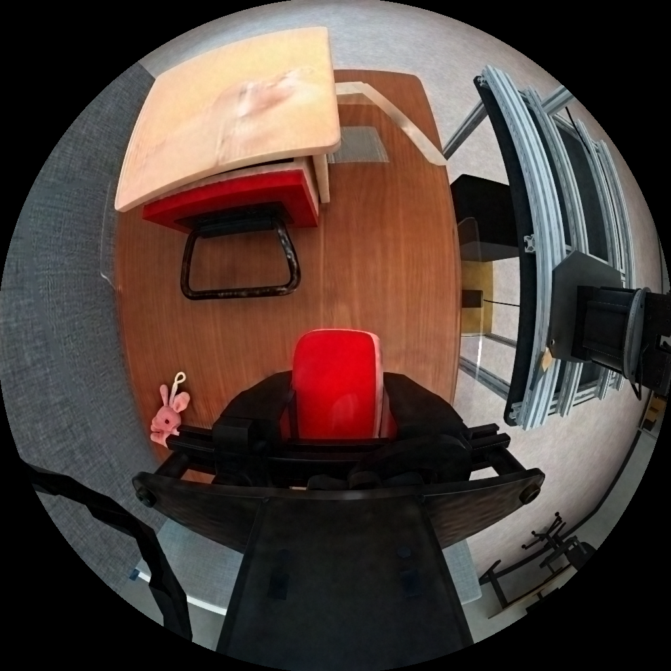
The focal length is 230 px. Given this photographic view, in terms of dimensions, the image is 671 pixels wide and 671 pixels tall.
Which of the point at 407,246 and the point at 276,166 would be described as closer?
the point at 276,166

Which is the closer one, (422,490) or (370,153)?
(422,490)

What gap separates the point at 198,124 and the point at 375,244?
171 millimetres

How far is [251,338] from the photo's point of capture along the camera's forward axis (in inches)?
8.31

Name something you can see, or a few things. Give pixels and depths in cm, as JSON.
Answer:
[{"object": "wooden drawer box", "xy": [232, 115], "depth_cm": 8.2}, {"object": "pink plush toy", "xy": [164, 415], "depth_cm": 20.4}]

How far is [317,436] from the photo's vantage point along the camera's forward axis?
7.3 cm

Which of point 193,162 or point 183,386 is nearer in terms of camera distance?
point 193,162

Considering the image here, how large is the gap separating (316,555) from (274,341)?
0.199 m

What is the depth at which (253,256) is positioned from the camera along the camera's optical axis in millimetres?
197

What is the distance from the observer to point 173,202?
10.7 centimetres

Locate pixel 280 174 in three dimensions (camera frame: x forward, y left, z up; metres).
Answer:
(0.105, 0.030, 0.088)

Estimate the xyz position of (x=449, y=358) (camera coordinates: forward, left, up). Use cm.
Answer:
(21.2, -11.4, -2.3)

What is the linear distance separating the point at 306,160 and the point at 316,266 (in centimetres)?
9.8

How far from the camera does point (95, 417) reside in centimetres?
15.7

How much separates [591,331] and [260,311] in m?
0.347

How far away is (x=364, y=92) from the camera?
159 millimetres

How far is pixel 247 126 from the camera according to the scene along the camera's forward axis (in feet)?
0.276

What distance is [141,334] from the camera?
212 millimetres
